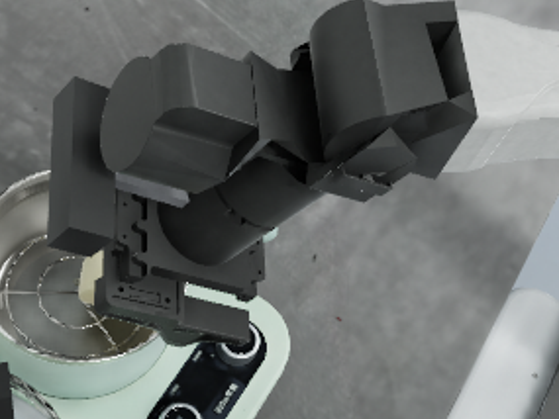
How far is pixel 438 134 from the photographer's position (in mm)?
488

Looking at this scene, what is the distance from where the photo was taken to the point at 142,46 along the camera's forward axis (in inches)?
40.76

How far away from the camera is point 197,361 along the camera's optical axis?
83.3 centimetres

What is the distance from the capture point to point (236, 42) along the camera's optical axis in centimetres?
106.1

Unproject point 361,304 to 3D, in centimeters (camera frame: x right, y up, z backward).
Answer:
(7.4, -8.6, -95.1)

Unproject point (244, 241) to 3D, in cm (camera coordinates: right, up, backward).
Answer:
(-1.9, -1.8, -58.2)

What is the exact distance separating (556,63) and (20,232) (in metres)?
0.477

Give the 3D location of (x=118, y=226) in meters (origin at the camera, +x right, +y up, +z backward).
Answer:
(-0.089, -0.009, -0.586)

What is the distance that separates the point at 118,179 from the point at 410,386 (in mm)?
454

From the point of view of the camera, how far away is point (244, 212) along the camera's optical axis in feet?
1.825

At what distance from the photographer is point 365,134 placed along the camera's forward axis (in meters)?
0.482

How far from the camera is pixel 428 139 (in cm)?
49.2

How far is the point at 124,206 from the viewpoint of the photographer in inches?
23.39

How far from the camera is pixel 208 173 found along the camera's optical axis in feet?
1.678
